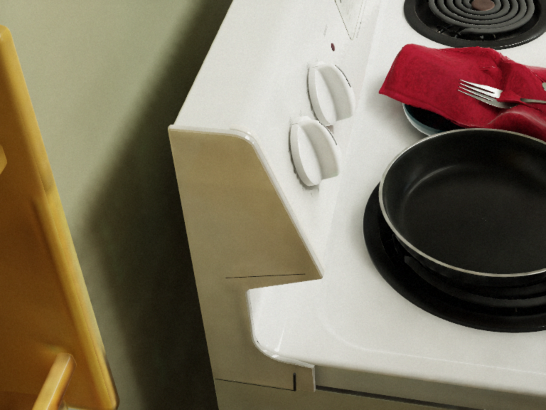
Input: How much distance lies between the stove knob seen at <331, 104> and the fork seen at <505, 106>, point to point? In cm, please. Digits only.
Output: 33.6
Input: Give the 3D distance separating the black pan seen at <473, 222> and point <532, 158>. In cm, please. Digits only.
Output: 10.3
Input: nearer the camera? the fork seen at <505, 106> or the stove knob seen at <331, 104>
Output: stove knob
